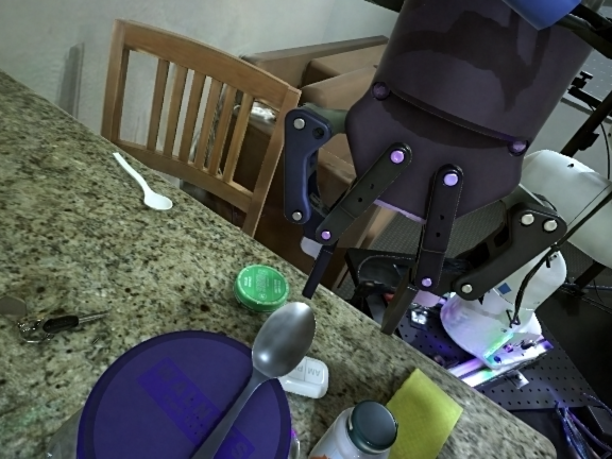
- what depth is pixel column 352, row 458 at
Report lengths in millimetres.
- roughly 324 millimeters
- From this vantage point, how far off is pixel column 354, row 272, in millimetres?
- roughly 987 millimeters
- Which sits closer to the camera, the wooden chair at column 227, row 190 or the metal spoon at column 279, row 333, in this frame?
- the metal spoon
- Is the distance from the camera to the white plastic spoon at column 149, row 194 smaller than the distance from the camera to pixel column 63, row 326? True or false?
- false
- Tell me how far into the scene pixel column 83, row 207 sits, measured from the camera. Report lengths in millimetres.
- roughly 547 millimeters
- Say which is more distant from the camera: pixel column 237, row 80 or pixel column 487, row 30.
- pixel column 237, row 80
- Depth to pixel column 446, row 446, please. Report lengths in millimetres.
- roughly 453 millimeters
